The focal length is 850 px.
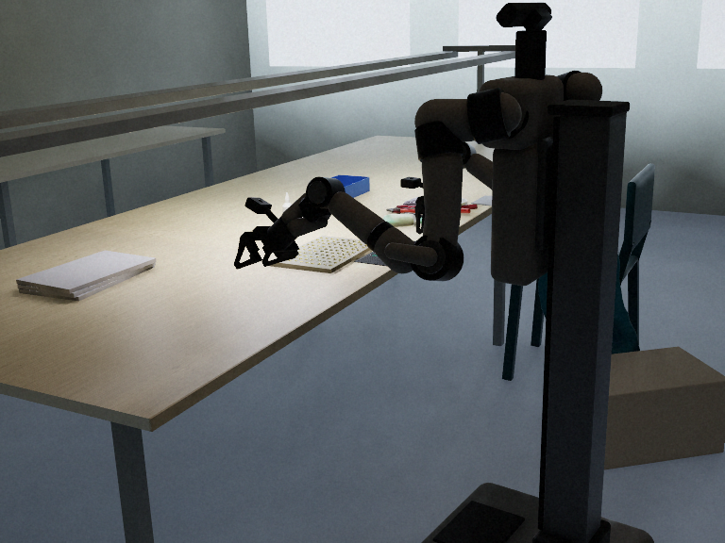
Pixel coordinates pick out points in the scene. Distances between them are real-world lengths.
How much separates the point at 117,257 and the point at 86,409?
889 mm

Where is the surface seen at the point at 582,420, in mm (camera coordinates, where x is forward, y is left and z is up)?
(1775, -458, -311)

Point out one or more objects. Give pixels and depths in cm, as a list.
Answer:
- grey jewellery display board (335, 267): 231.5 cm
- dark teal chair (643, 203): 313.5 cm

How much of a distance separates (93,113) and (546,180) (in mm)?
1227

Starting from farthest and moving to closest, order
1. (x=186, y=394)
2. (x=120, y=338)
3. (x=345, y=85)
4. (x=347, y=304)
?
1. (x=345, y=85)
2. (x=347, y=304)
3. (x=120, y=338)
4. (x=186, y=394)

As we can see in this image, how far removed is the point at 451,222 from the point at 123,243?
1402 millimetres

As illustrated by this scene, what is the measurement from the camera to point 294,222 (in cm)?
177.4

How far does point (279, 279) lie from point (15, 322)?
0.656 m

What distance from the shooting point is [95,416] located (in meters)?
1.559

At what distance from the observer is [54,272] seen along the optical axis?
2.261 metres

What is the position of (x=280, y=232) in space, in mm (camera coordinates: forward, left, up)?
(1779, 170, 82)

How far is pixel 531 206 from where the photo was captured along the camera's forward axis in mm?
1691

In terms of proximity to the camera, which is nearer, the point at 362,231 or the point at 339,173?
the point at 362,231

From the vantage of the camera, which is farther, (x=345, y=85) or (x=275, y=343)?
(x=345, y=85)

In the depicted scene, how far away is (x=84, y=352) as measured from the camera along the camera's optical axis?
70.97 inches

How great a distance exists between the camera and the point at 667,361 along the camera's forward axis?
2868 millimetres

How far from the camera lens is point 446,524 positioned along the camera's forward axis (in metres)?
2.085

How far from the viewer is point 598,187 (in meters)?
1.627
